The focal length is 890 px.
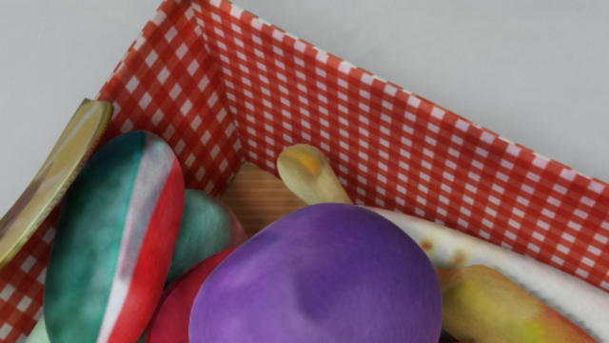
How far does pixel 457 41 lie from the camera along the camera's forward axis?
0.38m

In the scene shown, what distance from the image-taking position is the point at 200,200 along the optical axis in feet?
0.99

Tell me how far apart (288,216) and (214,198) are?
5.9cm

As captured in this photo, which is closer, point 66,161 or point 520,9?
point 66,161

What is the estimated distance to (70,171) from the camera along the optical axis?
0.801ft

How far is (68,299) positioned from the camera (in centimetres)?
26.1

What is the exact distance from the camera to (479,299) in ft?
0.89

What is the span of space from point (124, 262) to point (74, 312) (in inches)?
0.79

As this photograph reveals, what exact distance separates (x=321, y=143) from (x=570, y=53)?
0.12 metres

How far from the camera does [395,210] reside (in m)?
0.33

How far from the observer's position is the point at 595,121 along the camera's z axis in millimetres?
364

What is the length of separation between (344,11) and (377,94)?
12.9cm

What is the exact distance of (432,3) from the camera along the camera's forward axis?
1.284 feet

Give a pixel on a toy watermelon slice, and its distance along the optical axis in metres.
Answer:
[138, 244], 0.265 metres

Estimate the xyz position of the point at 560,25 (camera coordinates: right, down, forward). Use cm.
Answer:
(11.0, -6.3, 38.0)

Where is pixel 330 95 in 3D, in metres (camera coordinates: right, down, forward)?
(0.009, -0.025, 0.293)

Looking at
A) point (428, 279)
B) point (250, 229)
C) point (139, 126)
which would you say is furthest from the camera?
point (250, 229)

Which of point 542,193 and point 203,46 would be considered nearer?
point 542,193
